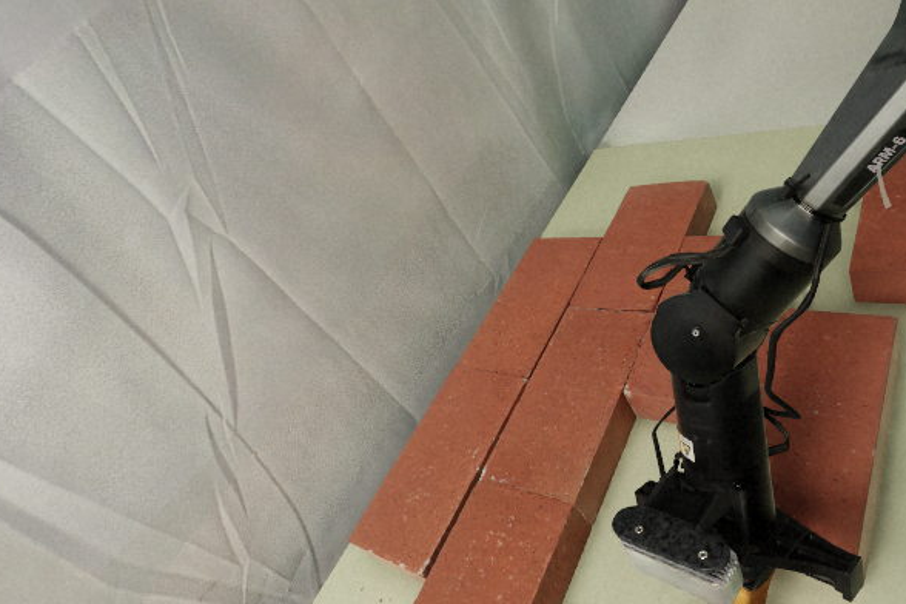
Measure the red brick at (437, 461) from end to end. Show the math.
Actual size ≈ 23.8 cm
Edge pixels: (384, 563), (486, 371)
Size in the image = √((486 - 384)² + (563 - 371)²) = 217 px
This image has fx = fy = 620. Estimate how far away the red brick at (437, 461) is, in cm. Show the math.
Depth = focal length × actual size / size in the image = 620 × 23.8 / 217 = 68.0 cm
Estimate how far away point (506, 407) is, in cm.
70.5
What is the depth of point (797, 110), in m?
0.94
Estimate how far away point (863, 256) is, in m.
0.63
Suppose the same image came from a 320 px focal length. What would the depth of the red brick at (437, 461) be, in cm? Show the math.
Depth = focal length × actual size / size in the image = 320 × 23.8 / 217 = 35.1 cm
